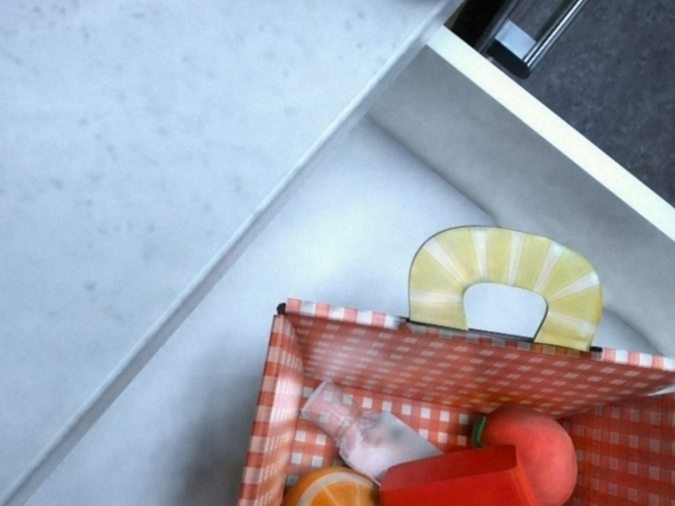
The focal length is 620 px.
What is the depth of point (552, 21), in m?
0.557
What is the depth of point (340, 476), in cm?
27.8
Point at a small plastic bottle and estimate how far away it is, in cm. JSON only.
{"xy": [340, 419], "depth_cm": 29.0}
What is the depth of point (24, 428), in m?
0.153
